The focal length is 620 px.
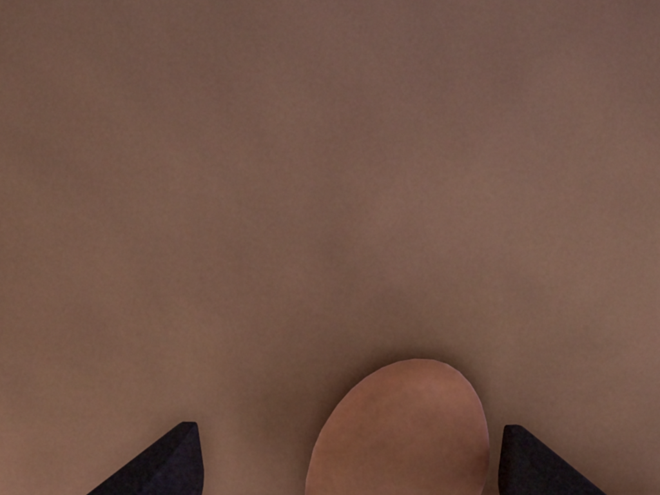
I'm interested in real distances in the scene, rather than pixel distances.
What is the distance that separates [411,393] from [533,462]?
2.1 centimetres

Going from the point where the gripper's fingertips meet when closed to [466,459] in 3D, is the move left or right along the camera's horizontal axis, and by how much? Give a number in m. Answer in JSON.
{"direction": "right", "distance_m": 0.019}

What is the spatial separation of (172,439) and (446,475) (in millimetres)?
46

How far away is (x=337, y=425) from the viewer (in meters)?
0.106

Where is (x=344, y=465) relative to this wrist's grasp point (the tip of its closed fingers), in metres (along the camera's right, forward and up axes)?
(-0.001, -0.012, 0.001)

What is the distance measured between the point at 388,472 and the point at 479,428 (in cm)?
1.6

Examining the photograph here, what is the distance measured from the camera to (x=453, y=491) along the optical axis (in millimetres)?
103

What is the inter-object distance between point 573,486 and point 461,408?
21 millimetres

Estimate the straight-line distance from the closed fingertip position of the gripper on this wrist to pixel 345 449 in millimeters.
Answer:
13

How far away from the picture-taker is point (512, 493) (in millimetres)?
105

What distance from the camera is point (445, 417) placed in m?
0.099

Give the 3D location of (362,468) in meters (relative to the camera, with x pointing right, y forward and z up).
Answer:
(0.005, 0.102, -0.036)

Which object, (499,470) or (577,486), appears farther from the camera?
(499,470)

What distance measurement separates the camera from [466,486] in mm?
103

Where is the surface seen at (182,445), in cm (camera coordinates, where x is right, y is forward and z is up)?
(-2.5, 10.3, -3.3)

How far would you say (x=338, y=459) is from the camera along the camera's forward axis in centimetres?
10.4

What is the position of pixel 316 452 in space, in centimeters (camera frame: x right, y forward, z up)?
(-0.2, 11.0, -3.6)

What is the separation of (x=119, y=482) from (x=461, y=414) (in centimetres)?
5.3

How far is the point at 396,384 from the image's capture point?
102mm

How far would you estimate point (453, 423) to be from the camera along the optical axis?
0.100m

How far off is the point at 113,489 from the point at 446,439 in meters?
0.051

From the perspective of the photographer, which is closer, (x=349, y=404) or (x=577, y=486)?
(x=577, y=486)

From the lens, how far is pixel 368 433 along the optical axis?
0.101 meters
